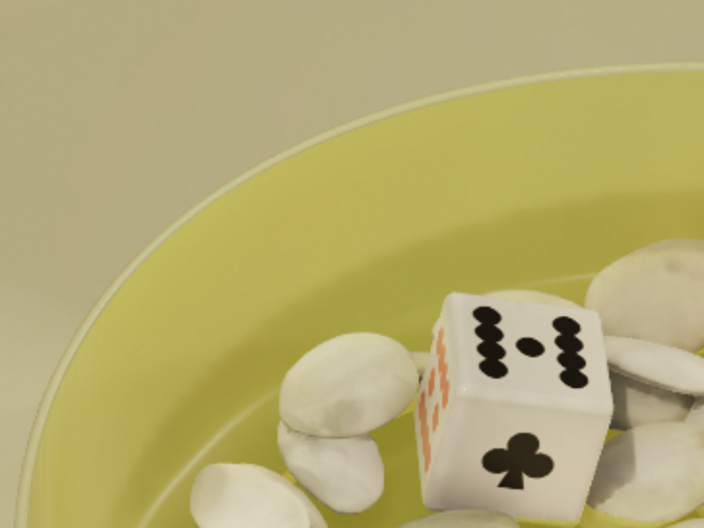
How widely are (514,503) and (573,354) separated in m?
0.015

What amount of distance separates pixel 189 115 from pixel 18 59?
0.019 meters

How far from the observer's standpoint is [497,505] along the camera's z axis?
500 mm

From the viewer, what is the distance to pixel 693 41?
58.1 centimetres

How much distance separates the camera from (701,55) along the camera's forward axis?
0.579m

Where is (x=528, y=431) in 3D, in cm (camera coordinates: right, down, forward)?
(1.7, 1.6, 49.4)

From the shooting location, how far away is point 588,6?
58.3 centimetres

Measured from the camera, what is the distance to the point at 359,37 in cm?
56.8

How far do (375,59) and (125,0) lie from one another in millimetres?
28

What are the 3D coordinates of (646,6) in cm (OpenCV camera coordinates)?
(3.3, -2.9, 58.5)

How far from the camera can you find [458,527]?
495 millimetres

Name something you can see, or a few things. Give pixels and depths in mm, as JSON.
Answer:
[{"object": "white die", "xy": [505, 451], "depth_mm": 495}]

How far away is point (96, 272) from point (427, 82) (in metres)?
0.056

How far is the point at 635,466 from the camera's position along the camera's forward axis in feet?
1.664

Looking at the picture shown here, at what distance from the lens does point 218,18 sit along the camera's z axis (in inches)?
22.27
